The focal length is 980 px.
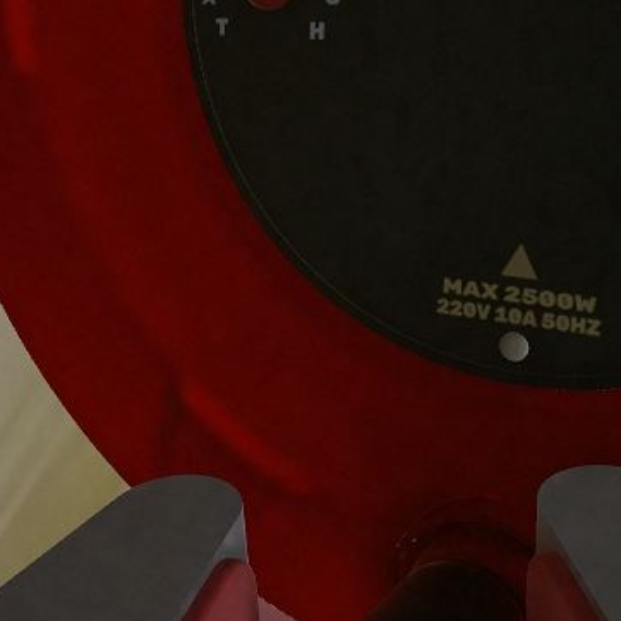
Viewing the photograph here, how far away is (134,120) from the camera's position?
185 millimetres

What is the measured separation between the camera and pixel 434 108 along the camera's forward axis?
0.521ft

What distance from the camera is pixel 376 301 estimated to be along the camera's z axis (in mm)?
172

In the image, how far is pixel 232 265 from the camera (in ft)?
0.604

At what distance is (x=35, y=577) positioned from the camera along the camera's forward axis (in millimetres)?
128

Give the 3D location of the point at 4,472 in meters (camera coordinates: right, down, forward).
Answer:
(-0.104, 0.055, 0.349)

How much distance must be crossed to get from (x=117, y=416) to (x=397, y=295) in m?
0.061

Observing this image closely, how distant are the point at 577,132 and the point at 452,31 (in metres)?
0.026

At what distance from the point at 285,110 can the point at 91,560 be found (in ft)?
0.270

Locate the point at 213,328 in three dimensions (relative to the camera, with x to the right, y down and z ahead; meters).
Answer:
(-0.018, 0.003, 0.184)

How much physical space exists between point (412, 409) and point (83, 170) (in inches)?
2.98

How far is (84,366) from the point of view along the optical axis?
0.194 meters

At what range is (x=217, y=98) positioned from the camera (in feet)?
0.583

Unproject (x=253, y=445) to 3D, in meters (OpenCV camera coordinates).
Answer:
(-0.010, 0.024, 0.181)

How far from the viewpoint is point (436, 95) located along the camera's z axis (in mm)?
158

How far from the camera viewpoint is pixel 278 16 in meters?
0.168
